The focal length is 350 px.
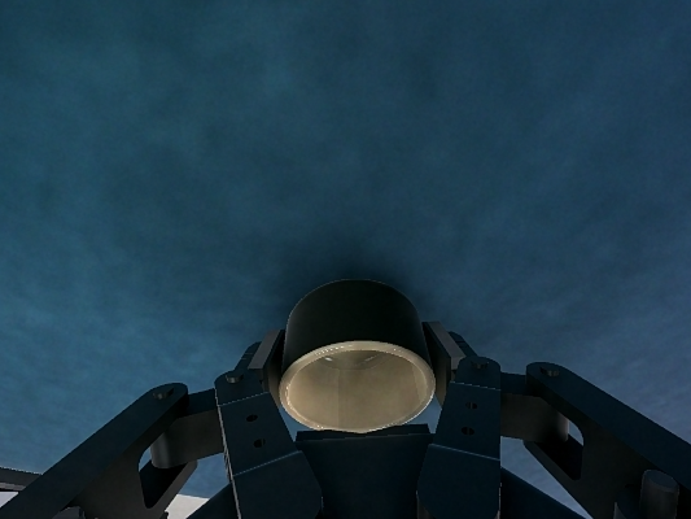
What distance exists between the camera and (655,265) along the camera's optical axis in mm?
148

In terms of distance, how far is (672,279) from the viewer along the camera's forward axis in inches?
6.05

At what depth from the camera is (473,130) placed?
0.113 metres

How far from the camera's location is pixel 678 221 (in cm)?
13.5

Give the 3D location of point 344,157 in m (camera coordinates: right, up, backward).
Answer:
(0.000, 0.034, -0.117)

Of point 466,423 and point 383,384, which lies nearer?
point 466,423

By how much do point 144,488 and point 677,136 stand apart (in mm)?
194

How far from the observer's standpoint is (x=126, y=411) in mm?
91

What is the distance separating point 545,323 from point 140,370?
20.5cm

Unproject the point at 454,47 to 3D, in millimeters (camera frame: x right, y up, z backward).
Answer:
(31, 61, -99)

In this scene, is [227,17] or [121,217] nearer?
[227,17]

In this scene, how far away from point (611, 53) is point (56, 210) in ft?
0.616

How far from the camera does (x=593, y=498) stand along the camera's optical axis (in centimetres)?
7.9

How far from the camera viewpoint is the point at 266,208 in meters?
0.128

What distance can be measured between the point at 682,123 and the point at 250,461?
6.33 inches

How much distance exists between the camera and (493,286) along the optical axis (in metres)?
0.153

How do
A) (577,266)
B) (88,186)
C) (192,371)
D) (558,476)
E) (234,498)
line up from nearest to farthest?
1. (234,498)
2. (558,476)
3. (88,186)
4. (577,266)
5. (192,371)

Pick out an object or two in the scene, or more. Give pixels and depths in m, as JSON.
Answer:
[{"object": "small round black container", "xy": [363, 374], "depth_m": 0.162}]
